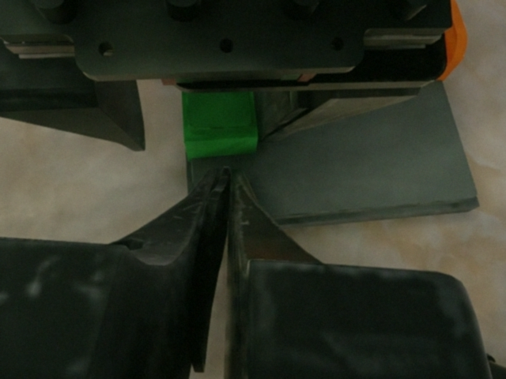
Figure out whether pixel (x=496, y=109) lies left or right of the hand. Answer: Right.
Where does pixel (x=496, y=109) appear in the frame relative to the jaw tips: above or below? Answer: Above.
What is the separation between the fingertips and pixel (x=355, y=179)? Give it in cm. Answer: 5.8 cm.
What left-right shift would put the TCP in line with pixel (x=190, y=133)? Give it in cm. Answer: Left: 1.7 cm.
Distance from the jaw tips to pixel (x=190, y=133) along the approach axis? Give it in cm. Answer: 1.8 cm.
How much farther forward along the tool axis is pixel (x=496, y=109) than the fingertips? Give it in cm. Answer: 6.5 cm.
